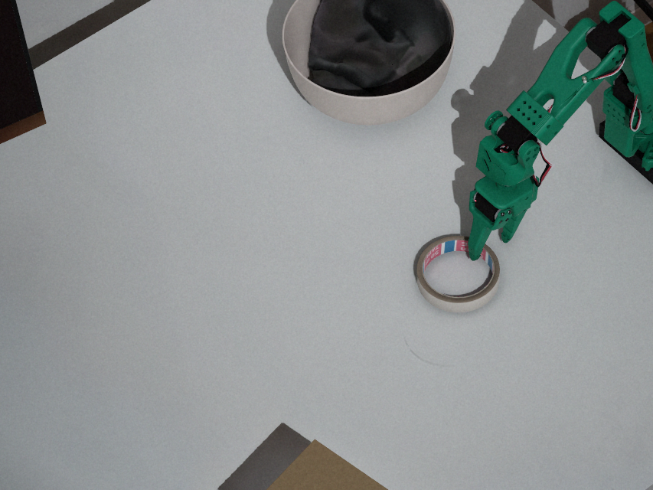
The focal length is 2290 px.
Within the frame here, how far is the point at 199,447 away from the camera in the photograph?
2.410 meters

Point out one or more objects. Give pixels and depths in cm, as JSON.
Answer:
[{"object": "cream bowl", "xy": [302, 78], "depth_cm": 259.9}]

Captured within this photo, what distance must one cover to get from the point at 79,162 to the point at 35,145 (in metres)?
0.060

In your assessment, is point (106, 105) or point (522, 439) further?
point (106, 105)

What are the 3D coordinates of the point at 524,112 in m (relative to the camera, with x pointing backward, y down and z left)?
(-2.397, -0.139, -0.207)

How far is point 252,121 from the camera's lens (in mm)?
2676

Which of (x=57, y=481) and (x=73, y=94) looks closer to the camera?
(x=57, y=481)

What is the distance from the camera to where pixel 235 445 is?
240.9cm

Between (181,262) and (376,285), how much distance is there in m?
0.221

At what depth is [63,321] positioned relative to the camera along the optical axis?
99.01 inches

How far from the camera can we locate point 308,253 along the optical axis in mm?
2557

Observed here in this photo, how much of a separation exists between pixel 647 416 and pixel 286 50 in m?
0.606

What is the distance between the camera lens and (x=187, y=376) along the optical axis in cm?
246.4

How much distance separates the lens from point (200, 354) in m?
2.481

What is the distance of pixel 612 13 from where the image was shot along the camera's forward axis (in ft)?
7.863

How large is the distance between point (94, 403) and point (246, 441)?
0.173m

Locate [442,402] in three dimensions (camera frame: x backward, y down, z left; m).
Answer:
(-2.430, 0.167, -0.123)
